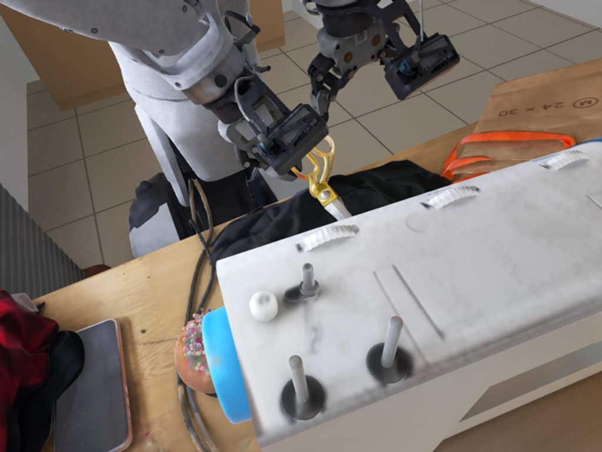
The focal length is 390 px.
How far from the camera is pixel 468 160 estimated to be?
55.6cm

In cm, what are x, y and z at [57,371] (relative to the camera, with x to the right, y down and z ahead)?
(-28.9, 17.3, 45.9)

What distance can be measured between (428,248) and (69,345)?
1.535ft

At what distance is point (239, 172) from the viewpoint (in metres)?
1.10

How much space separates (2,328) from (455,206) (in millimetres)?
491

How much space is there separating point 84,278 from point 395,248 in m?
1.33

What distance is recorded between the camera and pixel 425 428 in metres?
0.27

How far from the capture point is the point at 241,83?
0.40 m

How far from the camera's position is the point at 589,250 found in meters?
0.21

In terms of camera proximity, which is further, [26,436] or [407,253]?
[26,436]

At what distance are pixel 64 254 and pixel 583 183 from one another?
1336 millimetres

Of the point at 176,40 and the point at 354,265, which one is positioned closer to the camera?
the point at 354,265

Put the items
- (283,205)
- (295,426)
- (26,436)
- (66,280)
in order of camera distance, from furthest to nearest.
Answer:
1. (66,280)
2. (283,205)
3. (26,436)
4. (295,426)

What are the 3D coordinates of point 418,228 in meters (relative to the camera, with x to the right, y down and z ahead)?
(0.069, 0.001, 0.227)

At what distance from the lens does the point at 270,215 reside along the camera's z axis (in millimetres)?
580

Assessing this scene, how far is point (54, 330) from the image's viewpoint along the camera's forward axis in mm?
486

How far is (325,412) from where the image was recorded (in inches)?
6.53

